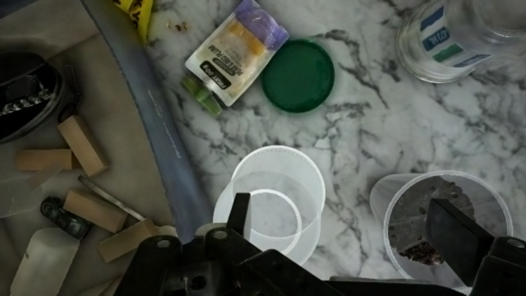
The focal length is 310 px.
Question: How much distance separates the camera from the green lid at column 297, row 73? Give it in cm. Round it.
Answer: Around 37 centimetres

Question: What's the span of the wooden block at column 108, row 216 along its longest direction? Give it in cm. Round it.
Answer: Around 8 centimetres

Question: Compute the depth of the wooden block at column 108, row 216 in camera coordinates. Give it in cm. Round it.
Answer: Around 39 centimetres

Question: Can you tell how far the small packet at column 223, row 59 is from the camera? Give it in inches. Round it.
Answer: Around 14 inches

